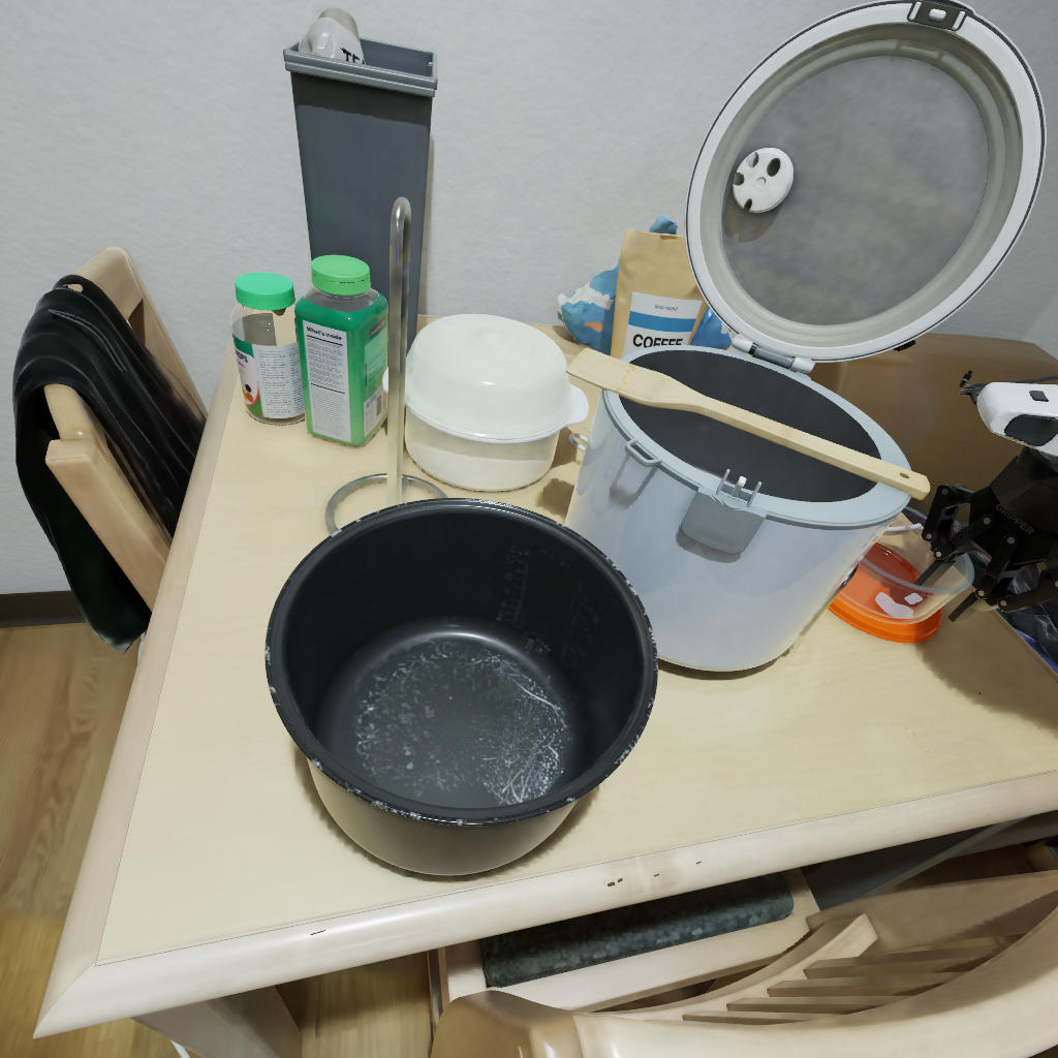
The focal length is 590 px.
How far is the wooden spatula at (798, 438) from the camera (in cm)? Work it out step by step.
Real size ≈ 29.9 cm
Edge pixels: (572, 361), (929, 484)
Size in pixels = √((929 - 572)² + (484 - 361)²) = 378 px
Depth = focal length × real size / size in pixels = 590 × 29.9 / 378 = 46.7 cm
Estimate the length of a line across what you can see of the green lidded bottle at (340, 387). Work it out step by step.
Real size ≈ 16.9 cm
Edge pixels: (340, 295), (340, 443)
Size in pixels = 443 - 295 = 148 px
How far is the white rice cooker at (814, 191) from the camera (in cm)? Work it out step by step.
Real size ≈ 26.8 cm
Edge pixels: (700, 146), (999, 265)
Size in pixels = √((999 - 700)² + (265 - 146)²) = 322 px
Depth = focal length × real size / size in pixels = 590 × 26.8 / 322 = 49.1 cm
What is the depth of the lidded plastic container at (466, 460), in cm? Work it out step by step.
Real size ≈ 17.8 cm
Edge pixels: (408, 452), (558, 434)
Size in pixels = √((558 - 408)² + (452 - 434)²) = 151 px
Depth = focal length × real size / size in pixels = 590 × 17.8 / 151 = 69.5 cm
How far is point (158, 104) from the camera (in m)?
0.75
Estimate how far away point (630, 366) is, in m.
0.52
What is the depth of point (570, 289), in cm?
105.0
